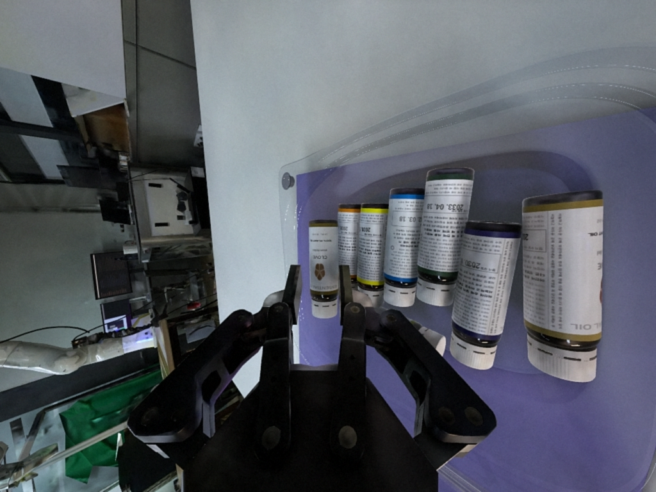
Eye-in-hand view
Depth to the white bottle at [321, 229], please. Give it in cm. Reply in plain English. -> Roughly 16.5 cm from the viewpoint.
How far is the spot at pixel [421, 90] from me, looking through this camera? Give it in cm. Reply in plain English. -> Estimated at 14.5 cm.
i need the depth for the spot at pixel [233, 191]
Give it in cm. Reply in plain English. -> It's about 40.5 cm away.
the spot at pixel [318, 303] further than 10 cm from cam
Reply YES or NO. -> YES.
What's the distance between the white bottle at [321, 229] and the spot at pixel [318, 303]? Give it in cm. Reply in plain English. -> Around 5.9 cm.
